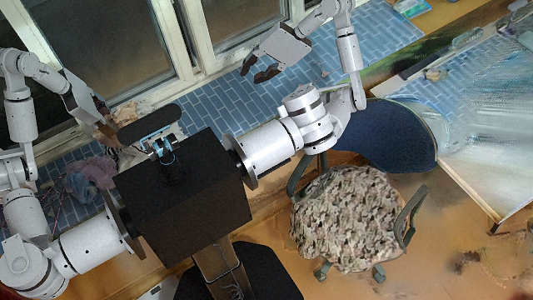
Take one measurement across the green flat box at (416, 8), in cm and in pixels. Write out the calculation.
True span ~ 12.6 cm
Edges: (404, 15), (428, 3)
Span in pixels = sqrt((428 - 404)**2 + (15 - 3)**2) = 27 px
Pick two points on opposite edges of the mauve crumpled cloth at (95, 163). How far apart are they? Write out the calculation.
True span ~ 10.5 cm
Edges: (89, 179), (100, 155)
Span in pixels = sqrt((100 - 89)**2 + (179 - 155)**2) = 26 px
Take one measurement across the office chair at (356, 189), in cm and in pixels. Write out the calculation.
True span ~ 76.7 cm
Edges: (332, 265), (387, 98)
Span in pixels = sqrt((387 - 332)**2 + (265 - 98)**2) = 176 px
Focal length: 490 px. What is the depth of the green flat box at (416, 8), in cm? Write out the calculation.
Distance from the camera = focal length * true span / span in pixels = 490 * 12.6 / 27 = 228.7 cm
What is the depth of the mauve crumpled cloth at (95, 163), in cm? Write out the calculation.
Distance from the camera = focal length * true span / span in pixels = 490 * 10.5 / 26 = 197.9 cm
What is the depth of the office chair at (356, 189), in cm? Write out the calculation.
Distance from the camera = focal length * true span / span in pixels = 490 * 76.7 / 176 = 213.5 cm
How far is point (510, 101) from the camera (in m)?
2.135
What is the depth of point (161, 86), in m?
2.020
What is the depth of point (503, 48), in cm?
230.9
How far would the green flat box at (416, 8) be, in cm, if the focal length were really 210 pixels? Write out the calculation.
Distance from the camera = focal length * true span / span in pixels = 210 * 12.6 / 27 = 98.0 cm
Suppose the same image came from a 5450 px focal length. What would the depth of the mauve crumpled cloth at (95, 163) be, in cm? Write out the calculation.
Distance from the camera = focal length * true span / span in pixels = 5450 * 10.5 / 26 = 2201.0 cm
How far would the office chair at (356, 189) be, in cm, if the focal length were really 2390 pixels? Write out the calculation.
Distance from the camera = focal length * true span / span in pixels = 2390 * 76.7 / 176 = 1041.6 cm
